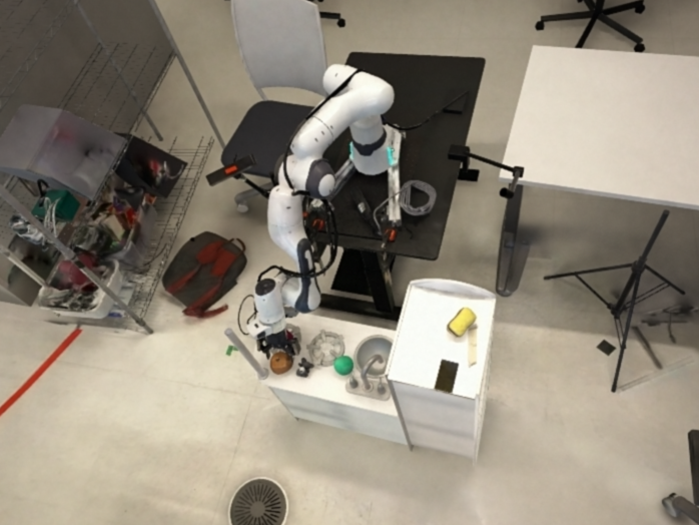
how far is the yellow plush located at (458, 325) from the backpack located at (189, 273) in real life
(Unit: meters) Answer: 1.7
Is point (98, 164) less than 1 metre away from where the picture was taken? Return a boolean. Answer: false
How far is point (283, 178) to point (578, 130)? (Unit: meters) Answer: 1.1
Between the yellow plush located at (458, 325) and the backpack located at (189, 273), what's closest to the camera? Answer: yellow plush
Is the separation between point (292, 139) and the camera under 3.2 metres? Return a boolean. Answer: true
